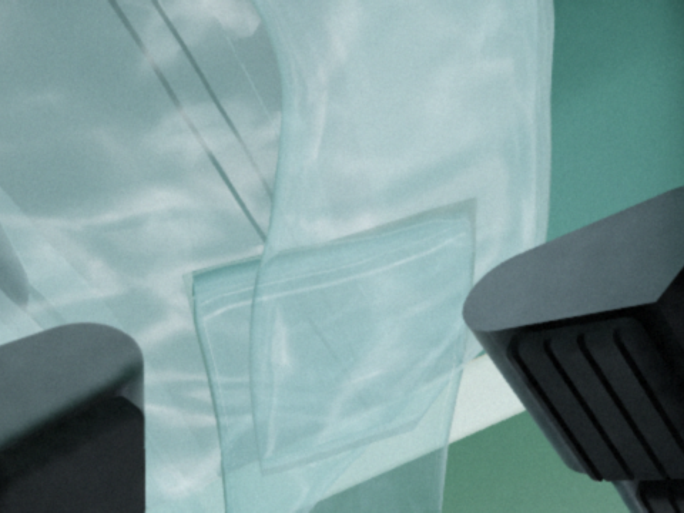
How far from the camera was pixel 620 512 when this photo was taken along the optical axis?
1.347ft

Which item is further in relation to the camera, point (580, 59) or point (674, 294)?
point (580, 59)

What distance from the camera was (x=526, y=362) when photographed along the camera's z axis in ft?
0.308

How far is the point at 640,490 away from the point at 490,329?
0.100 feet

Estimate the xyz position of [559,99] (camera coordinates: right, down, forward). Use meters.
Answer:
(0.050, -0.036, 0.217)

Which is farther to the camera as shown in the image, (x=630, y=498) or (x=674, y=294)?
(x=630, y=498)

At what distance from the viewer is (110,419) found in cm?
9.9

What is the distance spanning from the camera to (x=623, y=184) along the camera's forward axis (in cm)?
24.3

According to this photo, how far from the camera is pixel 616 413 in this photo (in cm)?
9.3

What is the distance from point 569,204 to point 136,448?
16.7cm

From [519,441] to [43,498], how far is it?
273 mm

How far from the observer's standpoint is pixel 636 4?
7.95 inches

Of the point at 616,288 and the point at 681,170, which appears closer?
the point at 616,288

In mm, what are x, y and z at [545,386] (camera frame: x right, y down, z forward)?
(20, 13, 95)

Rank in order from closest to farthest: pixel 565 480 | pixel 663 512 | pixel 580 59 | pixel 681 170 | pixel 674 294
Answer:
pixel 674 294 < pixel 663 512 < pixel 580 59 < pixel 681 170 < pixel 565 480

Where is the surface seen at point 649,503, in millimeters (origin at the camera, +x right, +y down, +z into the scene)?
(36, 29, 111)

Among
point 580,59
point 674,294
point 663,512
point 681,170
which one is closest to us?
point 674,294

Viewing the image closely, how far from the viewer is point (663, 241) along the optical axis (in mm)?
92

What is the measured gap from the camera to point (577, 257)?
0.098 meters

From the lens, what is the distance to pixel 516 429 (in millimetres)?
341
